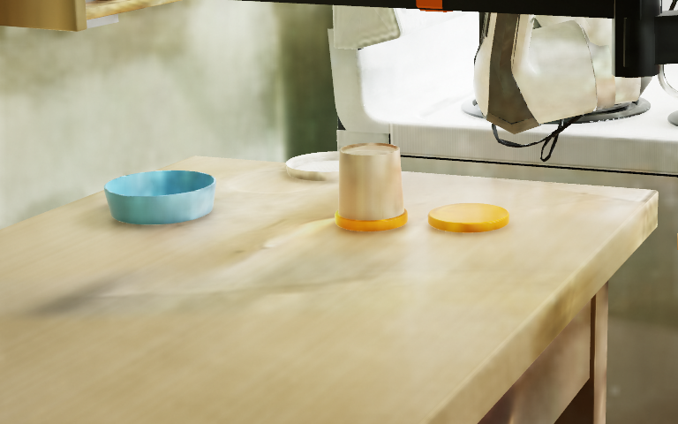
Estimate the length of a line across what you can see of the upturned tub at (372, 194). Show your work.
Physical size ≈ 5.7 cm
Opposite edges: (339, 187), (402, 187)
Size in pixels = 402 - 339 = 63 px
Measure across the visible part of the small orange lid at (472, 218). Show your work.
Physical size ≈ 7.2 cm
Opposite edges: (428, 218), (509, 218)
Size in pixels = 509 - 428 = 81 px
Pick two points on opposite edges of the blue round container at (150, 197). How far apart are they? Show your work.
Physical size ≈ 10.1 cm
Opposite edges: (105, 197), (214, 197)
Size in pixels = 214 - 105 = 109 px
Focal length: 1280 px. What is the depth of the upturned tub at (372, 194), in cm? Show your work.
Depth = focal length × physical size / size in pixels = 1280 × 5.7 / 63 = 115.8 cm
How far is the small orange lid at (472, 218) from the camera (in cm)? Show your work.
Depth = focal length × physical size / size in pixels = 1280 × 7.2 / 81 = 113.8 cm
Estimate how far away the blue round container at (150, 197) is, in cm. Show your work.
Depth = focal length × physical size / size in pixels = 1280 × 10.1 / 109 = 118.6 cm
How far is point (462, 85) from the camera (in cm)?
182.8
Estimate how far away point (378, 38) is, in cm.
156.8
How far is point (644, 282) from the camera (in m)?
1.497
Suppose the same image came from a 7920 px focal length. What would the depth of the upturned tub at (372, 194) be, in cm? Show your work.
Depth = focal length × physical size / size in pixels = 7920 × 5.7 / 63 = 716.6 cm
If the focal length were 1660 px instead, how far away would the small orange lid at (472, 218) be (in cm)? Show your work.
Depth = focal length × physical size / size in pixels = 1660 × 7.2 / 81 = 147.6 cm
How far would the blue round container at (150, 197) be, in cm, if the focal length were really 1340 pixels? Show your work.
Depth = focal length × physical size / size in pixels = 1340 × 10.1 / 109 = 124.2 cm
